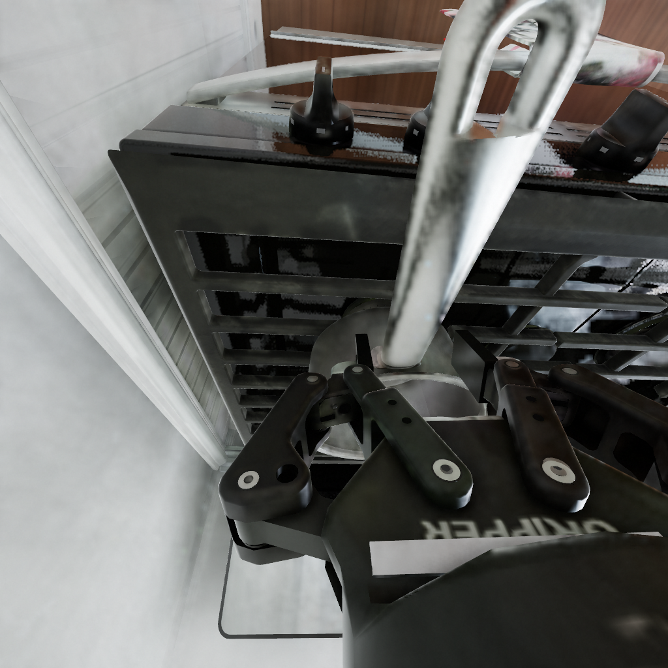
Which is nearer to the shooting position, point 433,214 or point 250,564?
point 433,214

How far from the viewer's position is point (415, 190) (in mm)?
78

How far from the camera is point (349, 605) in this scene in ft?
0.17

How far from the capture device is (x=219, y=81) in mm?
261

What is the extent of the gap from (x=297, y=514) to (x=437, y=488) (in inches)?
1.39

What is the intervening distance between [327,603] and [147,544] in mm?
295

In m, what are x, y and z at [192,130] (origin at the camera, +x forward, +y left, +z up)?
(0.216, 0.106, 0.152)

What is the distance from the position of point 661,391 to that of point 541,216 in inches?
14.22

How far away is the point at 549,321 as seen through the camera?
1.132ft

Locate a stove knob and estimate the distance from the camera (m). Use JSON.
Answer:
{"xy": [612, 145], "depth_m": 0.229}

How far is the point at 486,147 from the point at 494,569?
0.08 meters

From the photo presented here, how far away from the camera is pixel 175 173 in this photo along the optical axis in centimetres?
15.9

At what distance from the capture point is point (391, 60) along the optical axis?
0.24m

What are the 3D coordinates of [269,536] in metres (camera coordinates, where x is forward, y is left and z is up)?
(0.074, 0.017, -0.052)

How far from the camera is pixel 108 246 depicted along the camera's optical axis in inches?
11.34

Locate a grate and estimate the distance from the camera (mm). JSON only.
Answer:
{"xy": [358, 216], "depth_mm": 175}

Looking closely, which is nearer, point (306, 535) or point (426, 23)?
point (306, 535)

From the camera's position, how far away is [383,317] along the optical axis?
22.0 cm

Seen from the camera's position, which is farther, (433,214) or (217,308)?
(217,308)
